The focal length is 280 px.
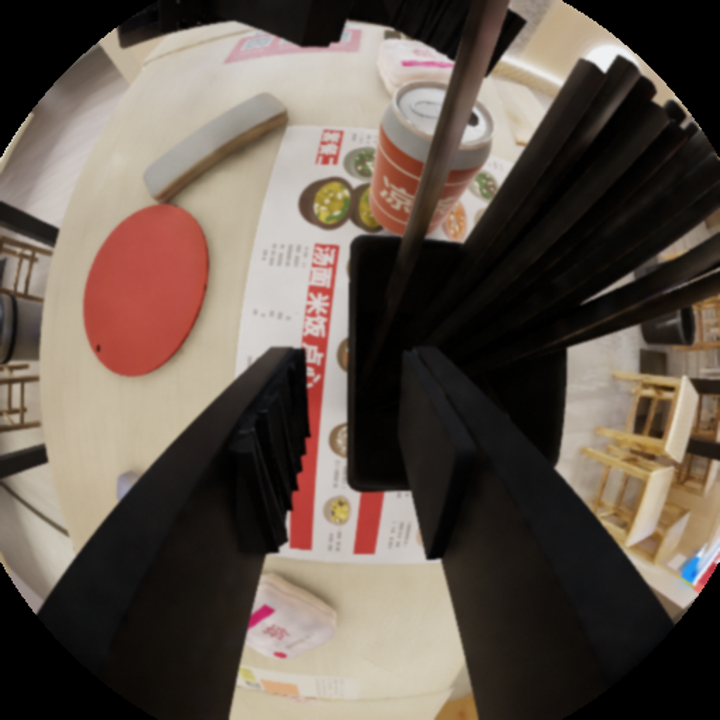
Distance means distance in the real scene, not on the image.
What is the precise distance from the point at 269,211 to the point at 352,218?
0.074 metres

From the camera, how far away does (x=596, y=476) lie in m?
1.021

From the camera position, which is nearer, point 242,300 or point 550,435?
point 550,435

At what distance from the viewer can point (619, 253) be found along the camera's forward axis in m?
0.052

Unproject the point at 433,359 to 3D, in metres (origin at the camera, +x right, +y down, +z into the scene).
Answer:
(0.018, 0.000, 0.066)

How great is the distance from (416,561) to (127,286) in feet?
1.273

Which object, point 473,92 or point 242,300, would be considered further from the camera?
point 242,300

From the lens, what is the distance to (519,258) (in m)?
0.077

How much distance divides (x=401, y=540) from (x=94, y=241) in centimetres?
46.2

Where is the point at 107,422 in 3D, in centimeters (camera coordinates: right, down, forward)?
(-26.4, 6.5, 20.9)

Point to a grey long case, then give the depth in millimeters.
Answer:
(259, 121), 197 millimeters

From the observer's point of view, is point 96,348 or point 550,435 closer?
point 550,435

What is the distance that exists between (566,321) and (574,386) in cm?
128.9

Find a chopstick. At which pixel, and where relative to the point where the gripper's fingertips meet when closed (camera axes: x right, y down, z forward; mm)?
(577, 169), offset (63, -64, -30)

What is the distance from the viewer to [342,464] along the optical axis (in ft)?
0.719

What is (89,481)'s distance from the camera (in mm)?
206

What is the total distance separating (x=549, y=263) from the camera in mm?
75

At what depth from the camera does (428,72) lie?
0.179 meters

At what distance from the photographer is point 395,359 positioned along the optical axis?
14.6cm
